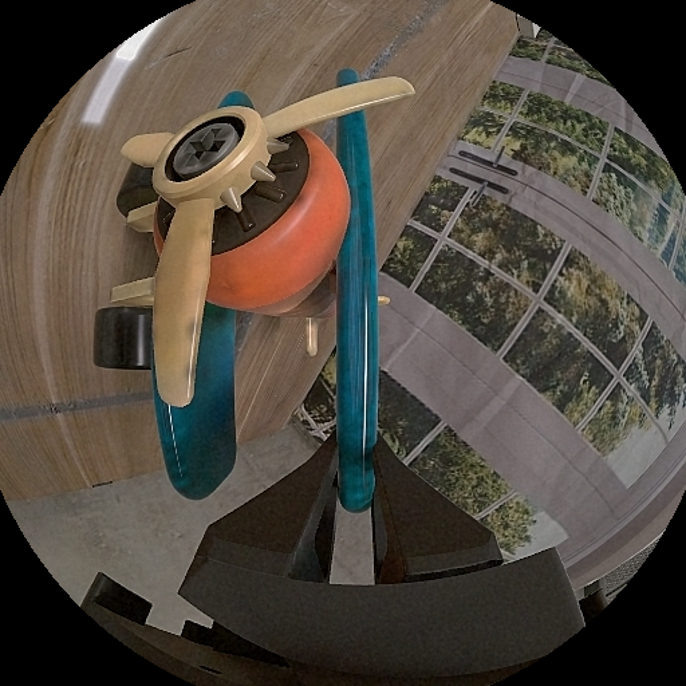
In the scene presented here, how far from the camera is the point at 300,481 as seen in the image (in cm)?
6.0

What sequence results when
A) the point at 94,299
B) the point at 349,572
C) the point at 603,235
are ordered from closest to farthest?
the point at 94,299
the point at 603,235
the point at 349,572

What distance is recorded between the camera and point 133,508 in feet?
0.93

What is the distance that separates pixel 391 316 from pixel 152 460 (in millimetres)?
536

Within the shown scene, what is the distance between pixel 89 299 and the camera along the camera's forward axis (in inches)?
6.15

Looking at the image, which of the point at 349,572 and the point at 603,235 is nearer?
the point at 603,235

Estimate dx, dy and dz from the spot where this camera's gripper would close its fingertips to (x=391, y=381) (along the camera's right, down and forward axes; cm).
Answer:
(8.9, 3.1, 37.7)

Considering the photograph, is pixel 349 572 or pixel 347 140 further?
pixel 349 572

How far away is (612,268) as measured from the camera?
235 millimetres

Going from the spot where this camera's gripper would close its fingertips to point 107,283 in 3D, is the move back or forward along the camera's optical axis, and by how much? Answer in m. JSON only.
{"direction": "forward", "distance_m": 0.056}

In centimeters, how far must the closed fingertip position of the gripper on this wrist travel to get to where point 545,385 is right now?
38.9

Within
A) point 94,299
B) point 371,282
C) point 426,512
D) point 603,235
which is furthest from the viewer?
point 603,235

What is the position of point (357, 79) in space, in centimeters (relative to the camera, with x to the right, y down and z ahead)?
(0.8, -14.9, 9.0)

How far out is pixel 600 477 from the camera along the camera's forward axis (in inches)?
9.54

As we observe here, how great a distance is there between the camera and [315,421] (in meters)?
0.60

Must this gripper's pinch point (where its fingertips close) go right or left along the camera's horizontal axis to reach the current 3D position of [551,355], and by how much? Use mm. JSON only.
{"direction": "right", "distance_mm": 326}

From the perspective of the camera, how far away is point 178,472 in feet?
0.27

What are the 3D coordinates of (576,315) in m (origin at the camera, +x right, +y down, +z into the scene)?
(0.369, -0.043, 0.286)

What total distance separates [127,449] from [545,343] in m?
0.69

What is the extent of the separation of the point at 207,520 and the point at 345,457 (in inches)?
18.74

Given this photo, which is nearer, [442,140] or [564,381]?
[564,381]

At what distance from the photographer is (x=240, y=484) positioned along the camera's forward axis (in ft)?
1.52

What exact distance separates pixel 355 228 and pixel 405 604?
0.10 meters

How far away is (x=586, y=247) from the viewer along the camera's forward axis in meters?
0.26

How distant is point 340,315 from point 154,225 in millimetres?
74

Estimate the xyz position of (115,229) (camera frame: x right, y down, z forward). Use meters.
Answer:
(-0.197, -0.098, 0.145)

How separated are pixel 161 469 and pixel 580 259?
2.767ft
